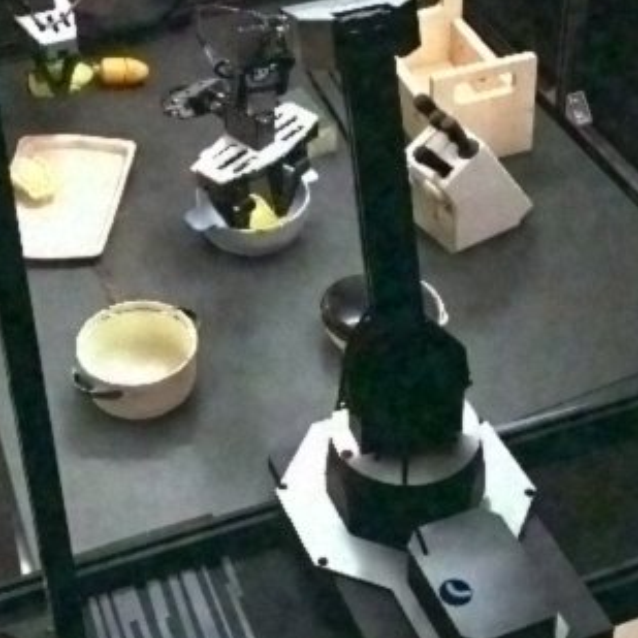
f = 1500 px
distance camera to the cream pot at (147, 345):
150 cm
distance the point at (370, 595) to the cream pot at (147, 345):
38 cm
more distant of the point at (149, 149) / the point at (358, 9):
the point at (149, 149)
